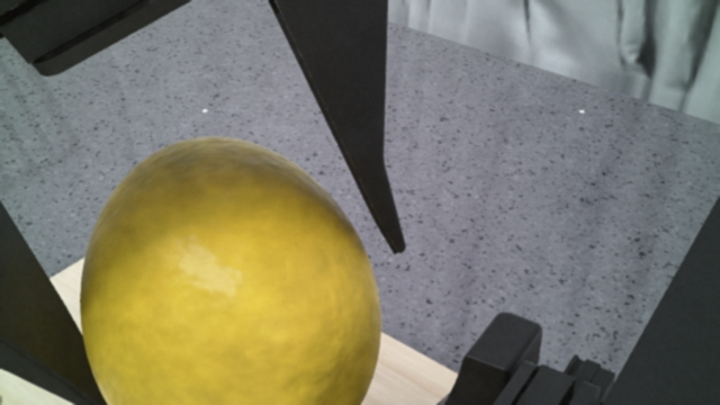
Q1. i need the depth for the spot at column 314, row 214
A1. approximately 18.4 cm

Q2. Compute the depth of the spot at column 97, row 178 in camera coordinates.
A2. approximately 52.6 cm

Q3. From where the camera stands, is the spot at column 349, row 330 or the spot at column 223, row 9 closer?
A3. the spot at column 349, row 330

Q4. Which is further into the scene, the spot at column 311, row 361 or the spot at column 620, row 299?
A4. the spot at column 620, row 299

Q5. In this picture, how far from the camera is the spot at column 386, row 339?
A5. approximately 39.7 cm

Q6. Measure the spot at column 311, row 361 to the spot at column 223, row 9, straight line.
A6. approximately 60.4 cm

